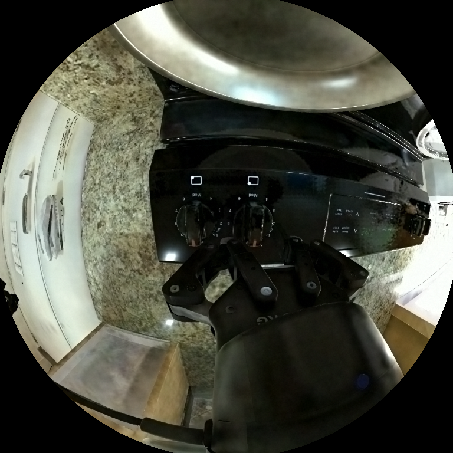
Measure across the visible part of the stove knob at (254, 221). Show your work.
Physical size: about 5.3 cm
Edges: (239, 205), (266, 235)
Size in pixels = sqrt((266 - 239)^2 + (235 - 205)^2) = 40 px
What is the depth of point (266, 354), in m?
0.03
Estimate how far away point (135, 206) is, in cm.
30.2
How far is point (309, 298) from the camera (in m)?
0.07
